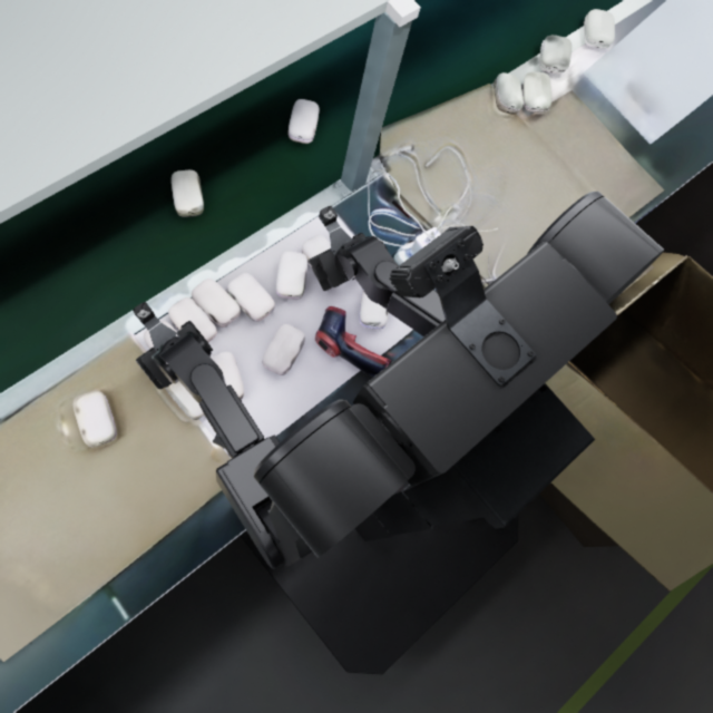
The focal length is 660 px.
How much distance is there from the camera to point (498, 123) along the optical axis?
1505 millimetres

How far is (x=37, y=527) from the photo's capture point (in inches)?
44.21

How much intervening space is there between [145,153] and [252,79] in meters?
0.569

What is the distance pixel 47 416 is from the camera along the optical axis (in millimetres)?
1178

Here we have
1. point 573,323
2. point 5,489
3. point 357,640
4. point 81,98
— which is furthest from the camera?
point 357,640

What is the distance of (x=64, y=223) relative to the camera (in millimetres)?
1297

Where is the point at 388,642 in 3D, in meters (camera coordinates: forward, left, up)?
(1.609, -0.078, -0.699)

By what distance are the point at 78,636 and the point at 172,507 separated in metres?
0.249

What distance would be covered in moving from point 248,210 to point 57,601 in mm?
808

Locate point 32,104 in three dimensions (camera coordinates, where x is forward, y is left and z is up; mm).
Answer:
(817, 402, 313)

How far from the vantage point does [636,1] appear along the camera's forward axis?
5.531 ft

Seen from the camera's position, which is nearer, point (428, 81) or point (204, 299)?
point (204, 299)

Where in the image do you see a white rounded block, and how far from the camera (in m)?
(287, 335), 1.247 m

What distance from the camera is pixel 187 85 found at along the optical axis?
0.857m

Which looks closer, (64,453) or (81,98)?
(81,98)

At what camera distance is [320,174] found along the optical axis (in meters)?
1.412

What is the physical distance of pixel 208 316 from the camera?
1260 mm

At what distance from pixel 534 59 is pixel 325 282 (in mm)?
821
